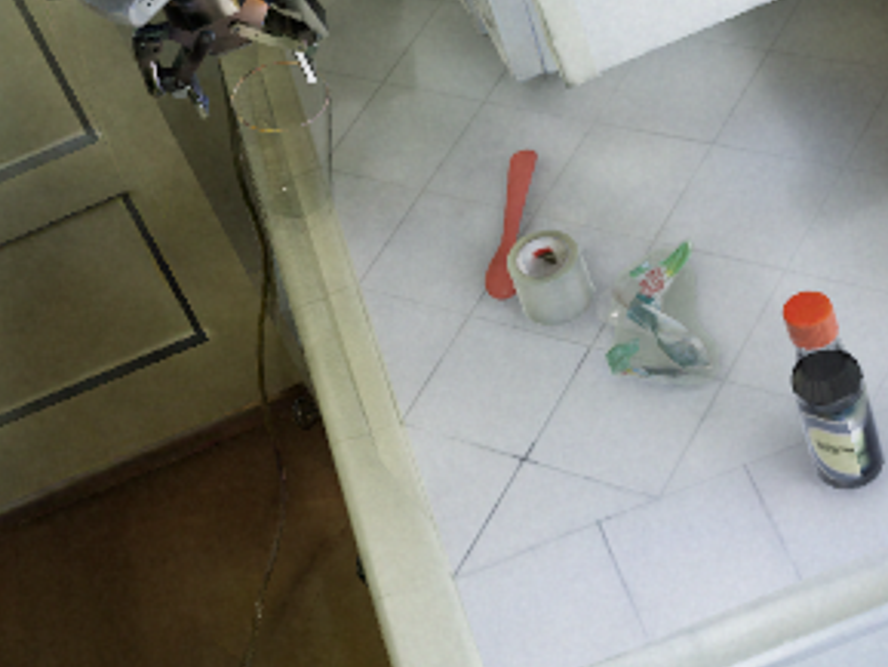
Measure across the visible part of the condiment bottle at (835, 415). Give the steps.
Physical size ≈ 4.6 cm
Edges: (802, 425), (871, 405)
Size in pixels = √((871 − 802)² + (425 − 405)²) = 72 px
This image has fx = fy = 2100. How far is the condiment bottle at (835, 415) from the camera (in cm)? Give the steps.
Distance = focal length × physical size / size in pixels = 2100 × 4.6 / 72 = 134.2 cm
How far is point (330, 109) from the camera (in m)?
1.864
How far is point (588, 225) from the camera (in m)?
1.658
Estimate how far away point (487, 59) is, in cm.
183.8
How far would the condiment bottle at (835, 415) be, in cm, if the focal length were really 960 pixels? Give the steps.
Distance = focal length × physical size / size in pixels = 960 × 4.6 / 72 = 61.3 cm
